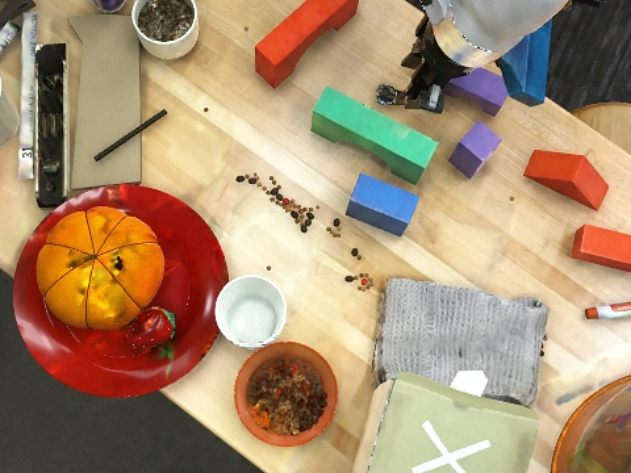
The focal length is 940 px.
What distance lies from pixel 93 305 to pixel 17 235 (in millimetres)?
186

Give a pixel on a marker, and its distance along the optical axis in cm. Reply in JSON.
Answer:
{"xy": [605, 312], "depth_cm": 113.6}

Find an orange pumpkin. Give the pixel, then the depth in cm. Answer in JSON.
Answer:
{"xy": [92, 266], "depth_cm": 102.5}

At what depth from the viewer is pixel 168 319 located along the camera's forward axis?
1.089 meters

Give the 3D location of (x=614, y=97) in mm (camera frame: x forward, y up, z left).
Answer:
(2250, 331, -714)

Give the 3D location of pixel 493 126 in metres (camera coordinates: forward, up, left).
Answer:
(1.200, 0.140, -0.227)

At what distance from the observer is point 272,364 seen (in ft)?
3.626

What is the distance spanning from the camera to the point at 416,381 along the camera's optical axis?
961 mm

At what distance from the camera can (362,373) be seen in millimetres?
1124

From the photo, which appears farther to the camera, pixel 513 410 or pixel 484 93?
pixel 484 93

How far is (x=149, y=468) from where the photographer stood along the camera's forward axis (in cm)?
204.3

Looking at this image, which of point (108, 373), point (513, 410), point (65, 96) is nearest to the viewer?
point (513, 410)

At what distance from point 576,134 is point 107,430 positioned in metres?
1.293

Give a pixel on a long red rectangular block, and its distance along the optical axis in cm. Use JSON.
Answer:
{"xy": [622, 256], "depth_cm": 113.0}

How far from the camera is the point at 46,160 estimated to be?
3.770ft

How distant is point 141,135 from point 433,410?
50.5cm

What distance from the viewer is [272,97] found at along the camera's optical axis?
1.196m

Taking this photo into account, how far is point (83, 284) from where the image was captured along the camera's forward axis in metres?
1.021

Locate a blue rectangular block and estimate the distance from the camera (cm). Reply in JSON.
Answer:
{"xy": [381, 196], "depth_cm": 109.6}

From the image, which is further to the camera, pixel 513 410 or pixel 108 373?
pixel 108 373

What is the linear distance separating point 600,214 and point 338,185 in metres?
0.330
